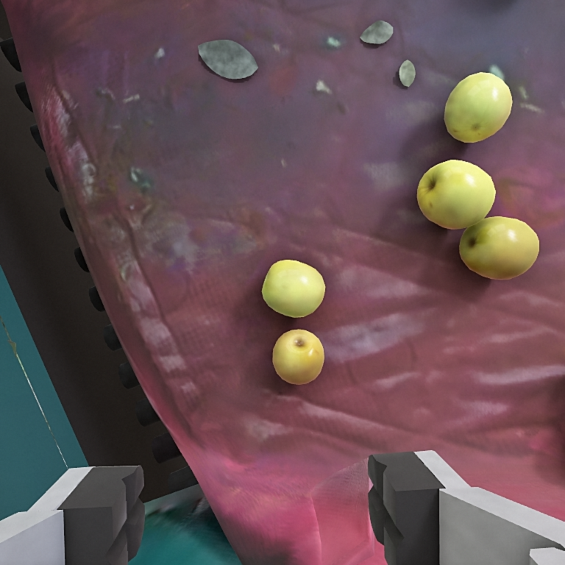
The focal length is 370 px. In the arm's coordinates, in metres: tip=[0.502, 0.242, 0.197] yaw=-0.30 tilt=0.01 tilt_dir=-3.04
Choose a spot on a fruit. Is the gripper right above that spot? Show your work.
Fruit: pixel (286, 294)
Spot straight below the gripper: (260, 356)
Error right in the picture ≈ 0.014 m
Error up in the picture ≈ 0.038 m
Picture right, in the arm's axes = (cos(yaw), sin(yaw)) = (cos(-0.30), sin(-0.30)) = (0.955, -0.296)
Picture up, in the arm's axes = (-sin(yaw), cos(yaw)) = (0.296, 0.955)
Move = error right × picture right + error up × picture up = 0.014 × (0.955, -0.296) + 0.038 × (0.296, 0.955) = (0.025, 0.032) m
Target = tip + move = (0.502, 0.242) + (0.025, 0.032) = (0.527, 0.274) m
Distance to move = √(0.025² + 0.032²) = 0.041 m
Lined up (within 0.02 m)? 0.041 ≥ 0.02, so no
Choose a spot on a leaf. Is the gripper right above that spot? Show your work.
Leaf: pixel (221, 54)
Spot straight below the gripper: (260, 356)
Error right in the picture ≈ -0.018 m
Error up in the picture ≈ 0.176 m
Picture right, in the arm's axes = (cos(yaw), sin(yaw)) = (cos(-0.30), sin(-0.30)) = (0.955, -0.296)
Picture up, in the arm's axes = (-sin(yaw), cos(yaw)) = (0.296, 0.955)
Move = error right × picture right + error up × picture up = -0.018 × (0.955, -0.296) + 0.176 × (0.296, 0.955) = (0.035, 0.173) m
Target = tip + move = (0.502, 0.242) + (0.035, 0.173) = (0.537, 0.415) m
Distance to move = √(0.035² + 0.173²) = 0.177 m
Lined up (within 0.02 m)? 0.177 ≥ 0.02, so no
